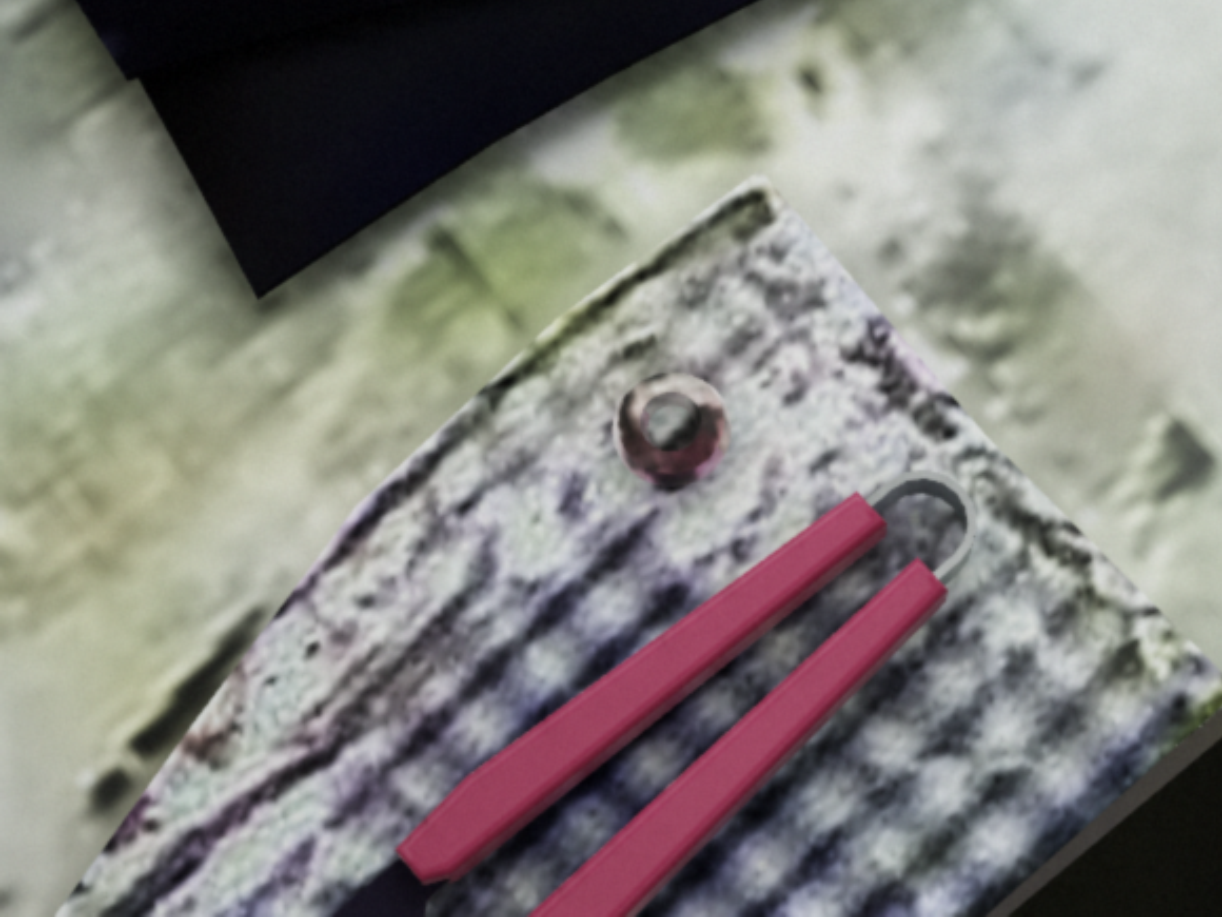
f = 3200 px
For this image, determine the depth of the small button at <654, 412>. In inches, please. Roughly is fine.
14 in.
